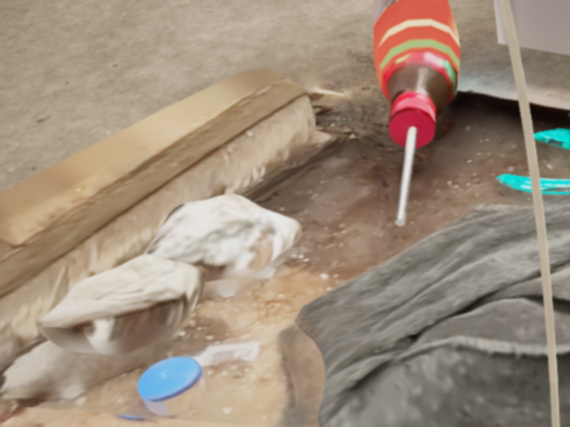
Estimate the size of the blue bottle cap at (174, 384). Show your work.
Real size ≈ 3.0 cm
Edge pixels: (141, 396), (202, 376)
Size in pixels = √((202 - 141)² + (396 - 376)²) = 64 px
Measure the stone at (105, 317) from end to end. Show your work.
Real size ≈ 8.3 cm
Edge pixels: (51, 341), (205, 275)
Size in pixels = √((205 - 51)² + (341 - 275)²) = 168 px
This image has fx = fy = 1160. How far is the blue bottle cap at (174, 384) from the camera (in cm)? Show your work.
Distance from the camera = focal length × real size / size in pixels = 1160 × 3.0 / 64 = 54.4 cm
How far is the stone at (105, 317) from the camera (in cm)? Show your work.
Distance from the camera = focal length × real size / size in pixels = 1160 × 8.3 / 168 = 57.3 cm
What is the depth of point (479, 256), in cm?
56.3
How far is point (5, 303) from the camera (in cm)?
60.3
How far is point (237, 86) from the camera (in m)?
0.762
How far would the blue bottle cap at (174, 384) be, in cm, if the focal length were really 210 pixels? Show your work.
Distance from the camera = focal length × real size / size in pixels = 210 × 3.0 / 64 = 9.8 cm
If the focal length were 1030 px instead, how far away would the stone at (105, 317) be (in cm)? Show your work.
Distance from the camera = focal length × real size / size in pixels = 1030 × 8.3 / 168 = 50.9 cm
